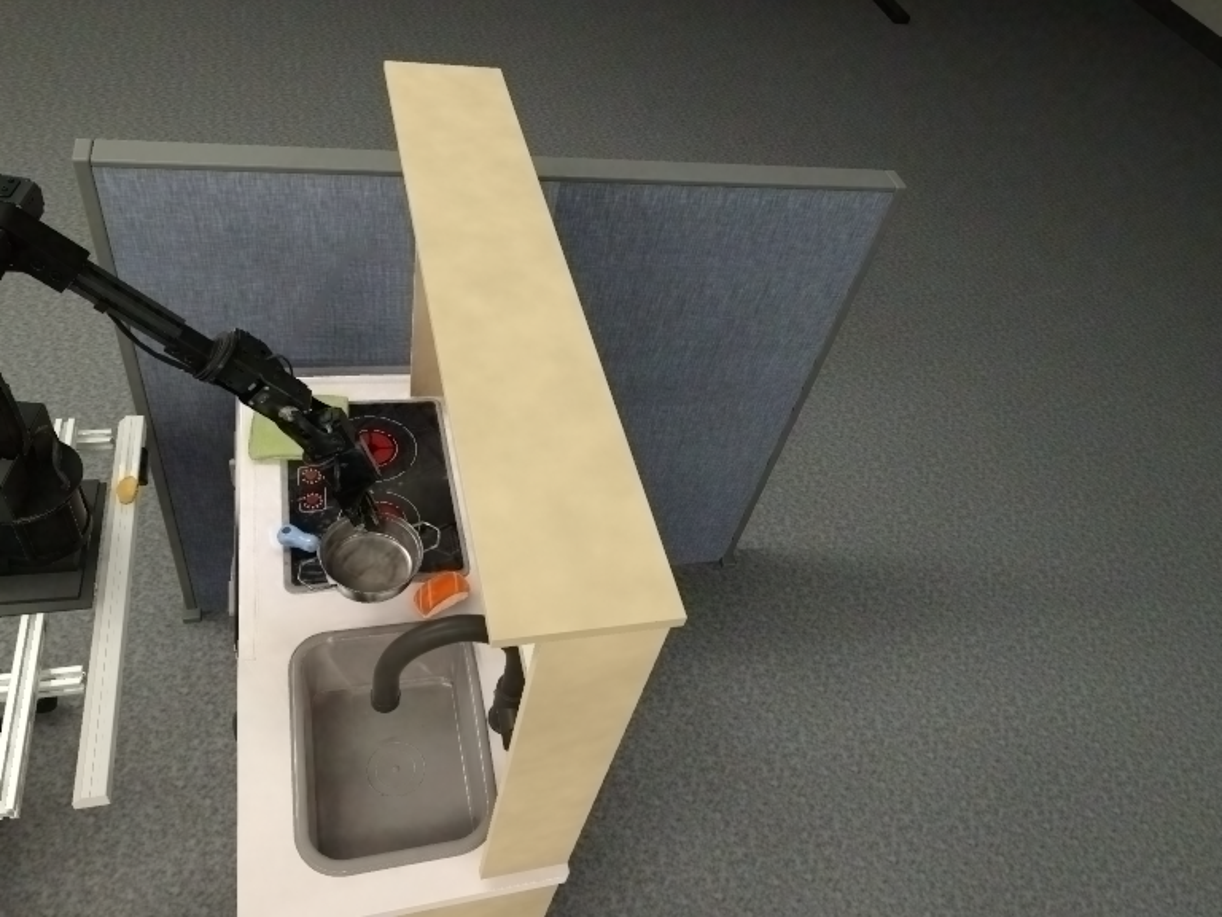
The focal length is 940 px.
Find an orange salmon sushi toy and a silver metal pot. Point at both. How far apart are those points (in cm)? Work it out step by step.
Orange salmon sushi toy: at (439, 593), depth ≈ 99.1 cm
Silver metal pot: at (354, 556), depth ≈ 95.2 cm
Offset across the image ≈ 9.1 cm
Depth offset = 99.1 - 95.2 = 3.9 cm
Straight-line distance = sqrt(offset across the image^2 + depth offset^2) = sqrt(9.1^2 + 3.9^2) = 9.9 cm
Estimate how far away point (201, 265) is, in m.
1.134
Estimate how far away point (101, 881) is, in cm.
134.7
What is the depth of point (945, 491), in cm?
222.2
